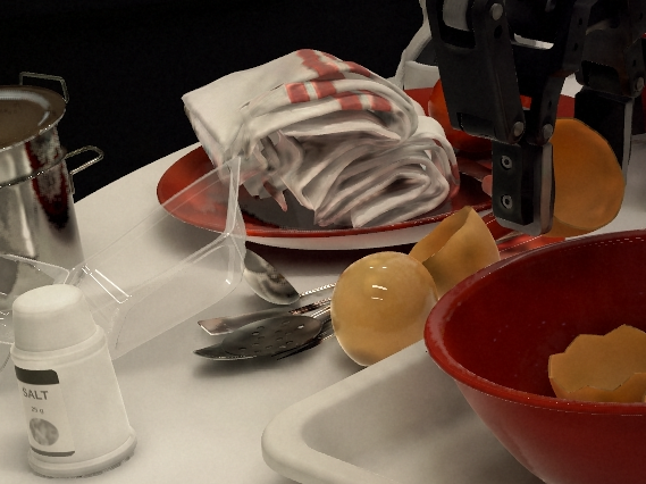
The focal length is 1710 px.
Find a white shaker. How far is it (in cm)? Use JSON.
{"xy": [52, 381], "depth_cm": 67.6}
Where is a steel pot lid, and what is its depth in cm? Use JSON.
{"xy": [11, 109], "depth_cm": 89.9}
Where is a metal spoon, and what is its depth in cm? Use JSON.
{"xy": [268, 285], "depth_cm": 81.1}
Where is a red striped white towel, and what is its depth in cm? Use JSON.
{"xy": [316, 122], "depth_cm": 87.8}
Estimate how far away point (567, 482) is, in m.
0.576
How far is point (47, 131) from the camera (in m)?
0.874
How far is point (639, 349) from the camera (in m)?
0.634
